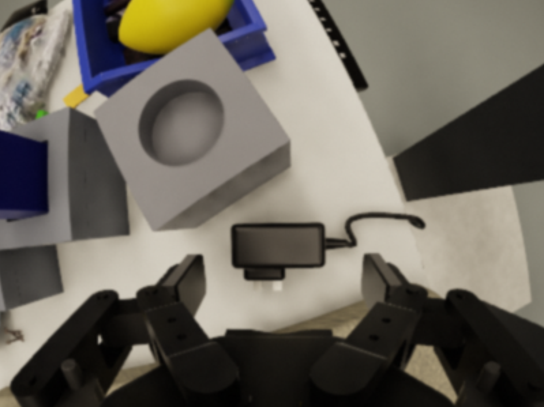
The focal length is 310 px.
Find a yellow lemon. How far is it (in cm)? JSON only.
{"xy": [176, 7], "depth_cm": 16.3}
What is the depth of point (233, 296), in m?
0.244
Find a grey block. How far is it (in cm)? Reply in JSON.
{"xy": [177, 135], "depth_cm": 18.1}
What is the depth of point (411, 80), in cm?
93.6
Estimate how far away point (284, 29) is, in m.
0.237
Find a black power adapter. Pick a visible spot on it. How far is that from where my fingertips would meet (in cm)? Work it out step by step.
Where the fingertips would meet: at (283, 269), depth ≈ 15.2 cm
Black power adapter: at (311, 241), depth ≈ 19.0 cm
Forward = object depth - fingertip depth = 19.0 - 15.2 = 3.8 cm
Right of the fingertips ≈ 1.8 cm
Down from the fingertips ≈ -1.2 cm
Straight-line distance = √(forward² + right² + down²) = √(3.8² + 1.8² + (-1.2)²) = 4.4 cm
